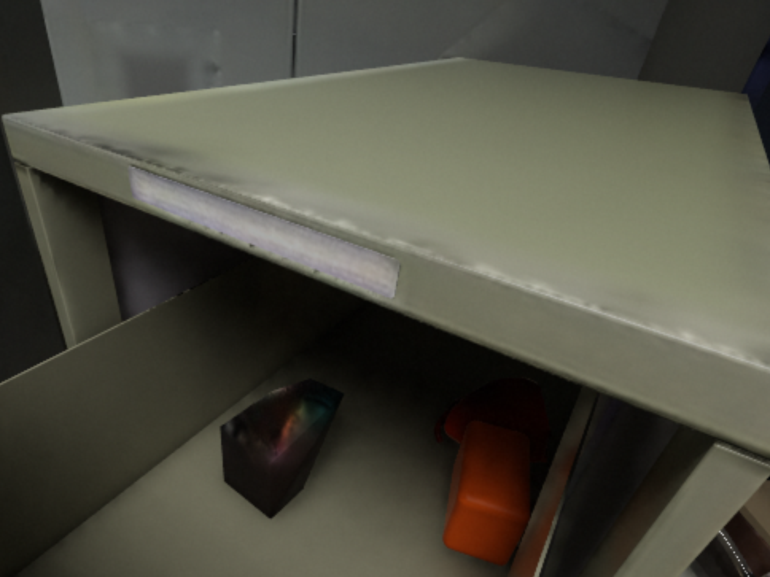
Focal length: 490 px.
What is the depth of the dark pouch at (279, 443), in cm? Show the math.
Real span ≈ 8.2 cm
Opposite edges: (227, 421), (315, 459)
Span in the image = sqrt((315 - 227)^2 + (459 - 421)^2) = 96 px
Distance from the camera = focal length * real span / span in the image = 490 * 8.2 / 96 = 41.9 cm
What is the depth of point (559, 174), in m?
0.256
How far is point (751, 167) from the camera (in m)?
0.295
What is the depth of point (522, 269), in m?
0.159
